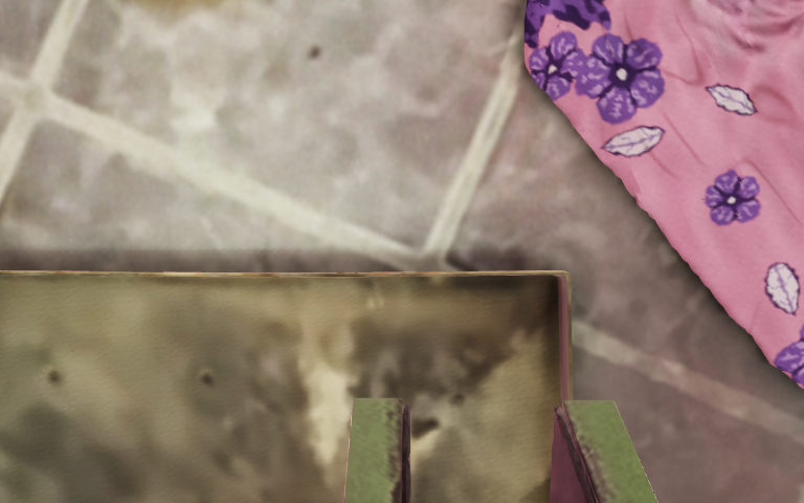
What left-right and up-down translation of the end effector aligns it with the surface at x=628, y=151, leaving depth alone? 0.059 m to the right and 0.017 m up
Along the direction of approach, how far does the surface at x=459, y=429 lie ahead of the tips? 0.126 m
Distance of the surface at x=657, y=111 from the gripper fingertips? 0.162 m
